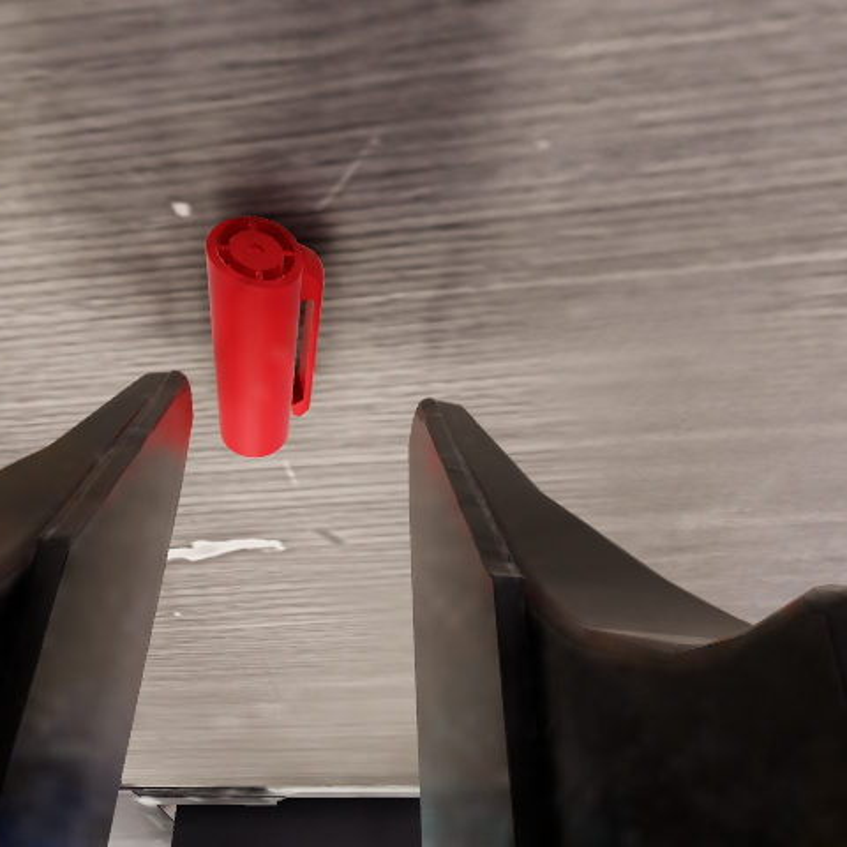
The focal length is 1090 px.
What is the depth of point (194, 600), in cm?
23.5
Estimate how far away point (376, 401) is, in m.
0.172
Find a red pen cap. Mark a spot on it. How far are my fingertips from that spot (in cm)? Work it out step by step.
Where the fingertips would meet: pixel (305, 380), depth ≈ 14.7 cm
Red pen cap: pixel (263, 336), depth ≈ 14.1 cm
Ahead = object depth - fingertip depth = 14.1 - 14.7 = -0.6 cm
Right of the fingertips ≈ -0.5 cm
Down from the fingertips ≈ -0.6 cm
Distance = √(ahead² + right² + down²) = √((-0.6)² + (-0.5)² + (-0.6)²) = 1.0 cm
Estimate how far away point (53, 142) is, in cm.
13.2
